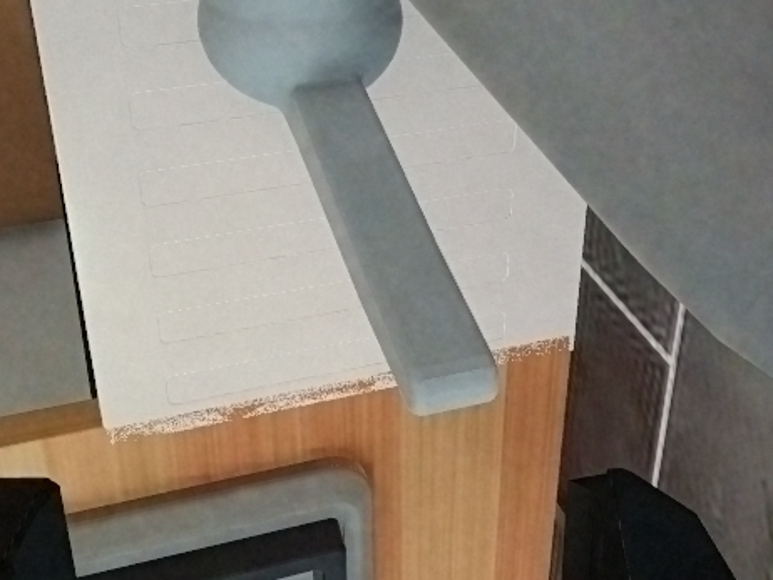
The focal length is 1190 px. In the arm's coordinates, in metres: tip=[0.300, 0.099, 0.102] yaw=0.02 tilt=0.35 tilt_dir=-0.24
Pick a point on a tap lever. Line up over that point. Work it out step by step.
Tap lever: pixel (419, 311)
Where the gripper would land: (148, 38)
Offset right in the picture ~ 0.020 m
Offset up in the picture ~ 0.004 m
Picture right, in the arm's axes = (cos(yaw), sin(yaw)) = (cos(0.02), sin(0.02)) = (1.000, 0.020)
Picture up, in the arm's axes = (-sin(yaw), cos(yaw)) = (-0.020, 1.000)
Move = offset right * picture right + offset up * picture up = 0.020 * (1.000, 0.020) + 0.004 * (-0.020, 1.000) = (0.020, 0.004) m
New position = tip + move = (0.300, 0.099) + (0.020, 0.004) = (0.320, 0.103) m
Distance to move = sqrt(0.020**2 + 0.004**2) = 0.02040 m
Lined up already (within 0.02 m)? 0.02040 >= 0.02, so no
